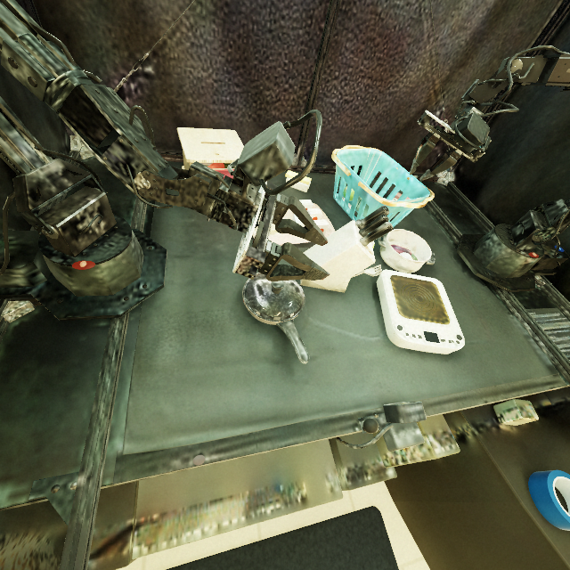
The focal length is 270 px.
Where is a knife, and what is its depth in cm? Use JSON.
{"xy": [370, 239], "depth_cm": 47.8}
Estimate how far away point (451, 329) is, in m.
0.54
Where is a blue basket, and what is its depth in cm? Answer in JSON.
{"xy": [412, 186], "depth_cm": 71.9}
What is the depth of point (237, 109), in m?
0.72
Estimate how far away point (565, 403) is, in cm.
72.4
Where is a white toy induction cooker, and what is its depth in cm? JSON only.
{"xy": [419, 312], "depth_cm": 55.2}
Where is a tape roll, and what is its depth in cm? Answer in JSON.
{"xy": [549, 501], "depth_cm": 56.2}
